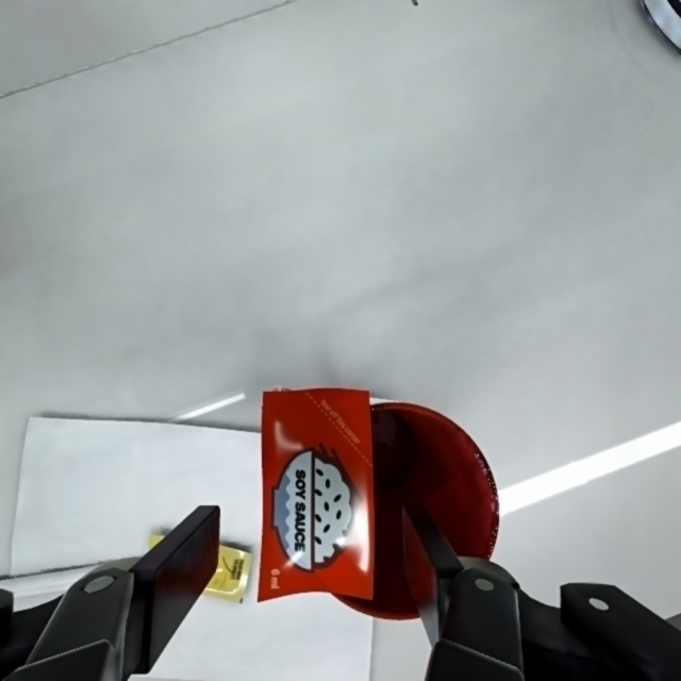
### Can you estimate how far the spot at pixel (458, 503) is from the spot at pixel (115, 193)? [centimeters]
34.9 cm

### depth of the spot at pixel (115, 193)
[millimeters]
256 mm

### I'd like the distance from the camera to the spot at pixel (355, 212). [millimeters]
254 mm

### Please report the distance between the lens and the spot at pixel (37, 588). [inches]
8.8 in

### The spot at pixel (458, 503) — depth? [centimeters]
15.6 cm

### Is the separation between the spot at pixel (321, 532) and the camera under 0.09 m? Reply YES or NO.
NO

